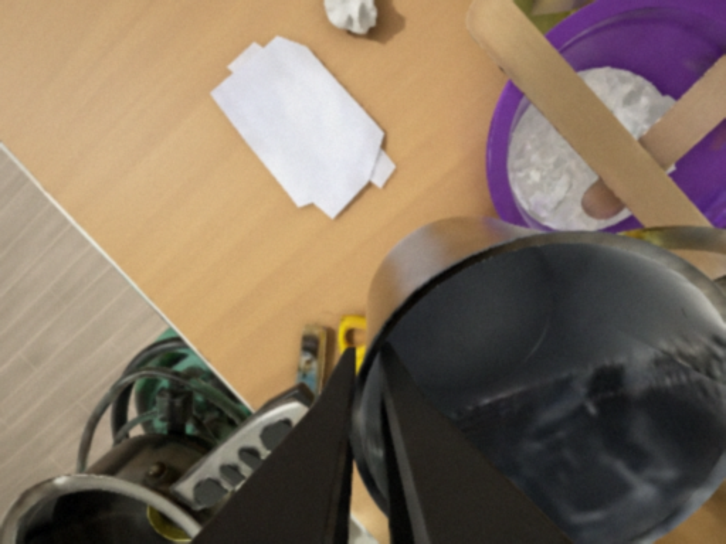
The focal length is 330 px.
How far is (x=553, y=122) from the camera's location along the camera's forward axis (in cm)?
18.4

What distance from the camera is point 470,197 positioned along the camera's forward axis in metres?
0.255

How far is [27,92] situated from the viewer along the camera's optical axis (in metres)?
0.261

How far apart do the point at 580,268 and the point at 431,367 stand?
3.31 inches

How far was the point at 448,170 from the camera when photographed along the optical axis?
0.825 feet

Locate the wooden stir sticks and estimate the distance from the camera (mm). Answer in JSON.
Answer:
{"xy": [560, 92], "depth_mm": 181}

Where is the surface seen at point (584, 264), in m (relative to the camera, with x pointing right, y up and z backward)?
(0.079, 0.003, -0.117)

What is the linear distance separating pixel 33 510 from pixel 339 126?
42.1 centimetres

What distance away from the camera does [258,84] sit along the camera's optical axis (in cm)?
24.4

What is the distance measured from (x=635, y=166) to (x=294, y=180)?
0.218 m

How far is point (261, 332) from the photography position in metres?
0.291

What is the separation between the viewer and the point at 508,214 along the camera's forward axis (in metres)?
0.199

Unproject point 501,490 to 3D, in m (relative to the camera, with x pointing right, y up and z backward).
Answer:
(0.019, -0.031, -0.047)

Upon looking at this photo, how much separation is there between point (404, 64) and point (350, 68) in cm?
3.9

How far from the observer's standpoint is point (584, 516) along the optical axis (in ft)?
0.336

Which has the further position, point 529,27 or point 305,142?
point 305,142

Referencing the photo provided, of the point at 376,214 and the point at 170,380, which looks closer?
the point at 376,214

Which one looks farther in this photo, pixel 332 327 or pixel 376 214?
pixel 332 327

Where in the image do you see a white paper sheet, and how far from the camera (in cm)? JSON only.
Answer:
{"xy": [304, 105], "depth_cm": 24.5}
